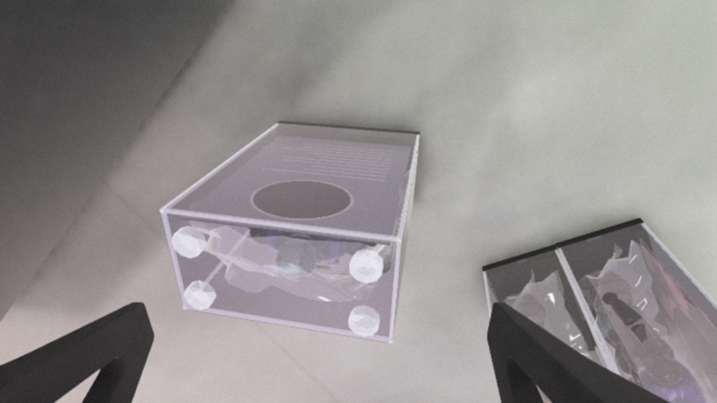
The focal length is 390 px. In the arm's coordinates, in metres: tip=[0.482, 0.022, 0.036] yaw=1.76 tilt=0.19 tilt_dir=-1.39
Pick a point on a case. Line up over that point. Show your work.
Case: pixel (273, 201)
Where the gripper would land: (338, 272)
Gap right in the picture ≈ -0.027 m
Gap up in the picture ≈ 0.017 m
Picture right, in the arm's axes = (cos(yaw), sin(yaw)) = (cos(1.76), sin(1.76)) = (-0.188, 0.982)
Picture up, in the arm's axes = (-sin(yaw), cos(yaw)) = (-0.982, -0.188)
Move = gap right * picture right + gap up * picture up = -0.027 * (-0.188, 0.982) + 0.017 * (-0.982, -0.188) = (-0.012, -0.030) m
Goal = tip + move = (0.482, 0.022) + (-0.012, -0.030) = (0.470, -0.008) m
Distance to move = sqrt((-0.012)^2 + (-0.030)^2) = 0.032 m
Lined up already (within 0.02 m)? 0.032 >= 0.02, so no
